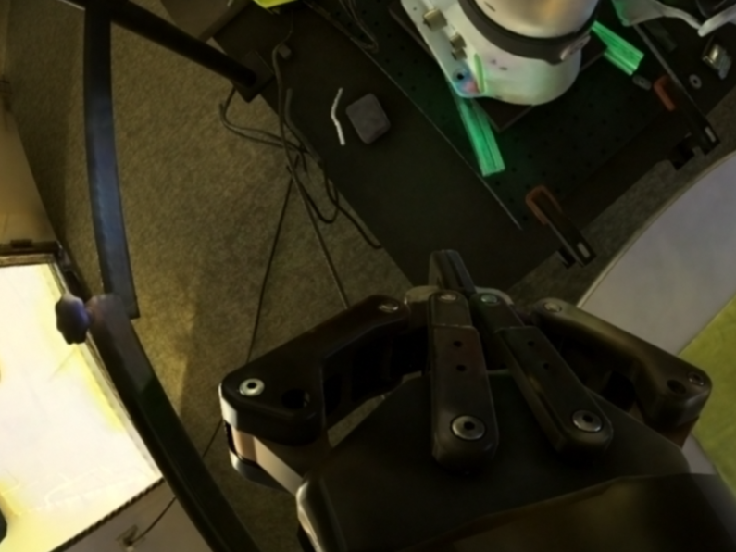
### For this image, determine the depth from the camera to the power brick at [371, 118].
49.7cm

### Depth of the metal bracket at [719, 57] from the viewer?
38.1cm

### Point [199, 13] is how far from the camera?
53.9cm

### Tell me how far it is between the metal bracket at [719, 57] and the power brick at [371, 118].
48.1cm

